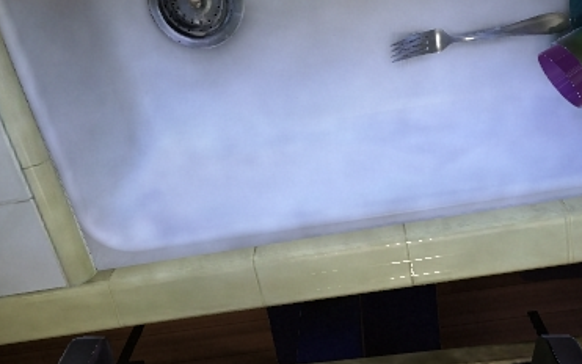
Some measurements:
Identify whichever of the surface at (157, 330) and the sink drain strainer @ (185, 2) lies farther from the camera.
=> the surface at (157, 330)
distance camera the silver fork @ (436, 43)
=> around 653 mm
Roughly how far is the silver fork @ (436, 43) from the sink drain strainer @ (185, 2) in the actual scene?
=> around 306 mm
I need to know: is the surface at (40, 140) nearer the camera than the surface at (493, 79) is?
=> yes
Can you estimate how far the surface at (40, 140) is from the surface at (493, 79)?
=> around 509 mm
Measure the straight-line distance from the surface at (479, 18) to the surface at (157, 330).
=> around 1520 mm
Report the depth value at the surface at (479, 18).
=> around 635 mm
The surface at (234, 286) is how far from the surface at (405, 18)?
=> around 358 mm
